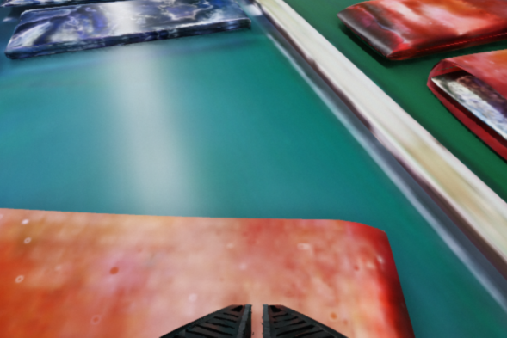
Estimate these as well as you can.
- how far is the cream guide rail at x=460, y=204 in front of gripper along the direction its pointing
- 66mm
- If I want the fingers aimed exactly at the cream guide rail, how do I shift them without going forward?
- 90mm right, 15mm up
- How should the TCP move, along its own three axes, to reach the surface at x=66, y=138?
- 115mm left, 40mm up, 119mm forward
